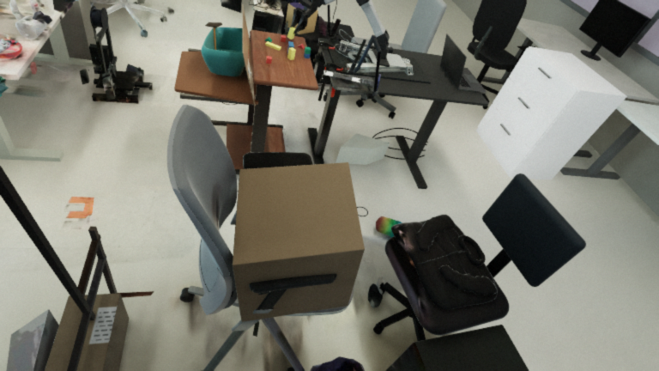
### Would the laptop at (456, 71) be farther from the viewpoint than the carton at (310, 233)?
Yes.

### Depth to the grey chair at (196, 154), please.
~108 cm.

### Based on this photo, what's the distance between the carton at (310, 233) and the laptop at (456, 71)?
~171 cm.

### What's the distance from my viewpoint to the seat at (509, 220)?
~158 cm.

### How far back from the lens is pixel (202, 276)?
~127 cm.

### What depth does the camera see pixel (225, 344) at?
~155 cm.

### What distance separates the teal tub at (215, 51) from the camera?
~194 cm.

